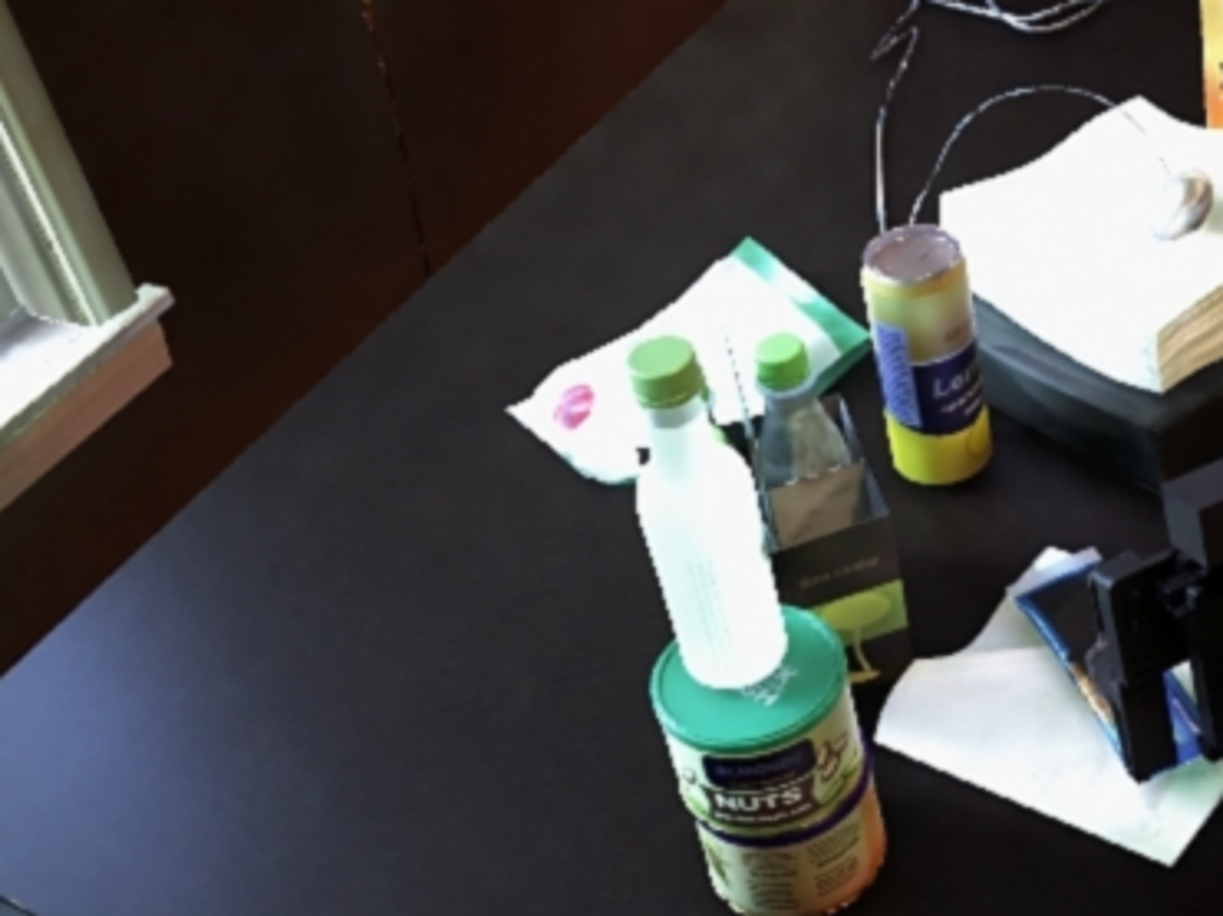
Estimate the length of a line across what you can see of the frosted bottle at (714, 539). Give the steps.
Real size ≈ 4.6 cm
Edges: (650, 553), (761, 530)
Size in pixels = √((761 − 650)² + (553 − 530)²) = 113 px
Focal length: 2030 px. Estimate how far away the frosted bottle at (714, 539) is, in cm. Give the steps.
Distance = focal length × real size ÷ size in pixels = 2030 × 4.6 ÷ 113 = 82.6 cm
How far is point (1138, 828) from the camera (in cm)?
94.5
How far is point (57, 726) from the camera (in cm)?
110.2
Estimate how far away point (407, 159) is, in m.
2.17
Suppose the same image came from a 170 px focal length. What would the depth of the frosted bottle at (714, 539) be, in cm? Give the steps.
Distance = focal length × real size ÷ size in pixels = 170 × 4.6 ÷ 113 = 6.9 cm
